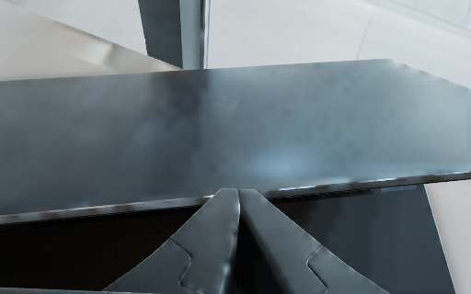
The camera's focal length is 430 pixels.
How should I move — left/right, up/down — so the gripper aims at the spot at [369, 263]? Measure in inches. Number only. Count right and up as positive.
[+4.4, -6.3]
does the spot at [358, 173] fall within 2 inches of gripper tips
no
Depth of the spot at [369, 263] from the viewer? Measure in inches. Number only.
13.7
Looking down the gripper's axis, how far ahead of the tips is the spot at [81, 129]? Measure in inches. Number only.
5.5
left or right for the spot at [81, 129]
left
